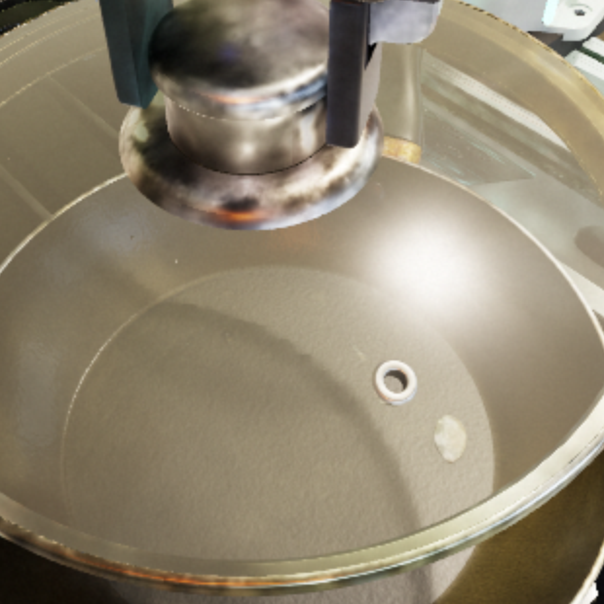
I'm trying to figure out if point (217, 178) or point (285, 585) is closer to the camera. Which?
Point (285, 585).
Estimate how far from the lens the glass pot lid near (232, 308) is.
Roughly 182 mm.
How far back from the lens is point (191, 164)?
Roughly 196 mm.
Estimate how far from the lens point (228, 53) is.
Roughly 181 mm.
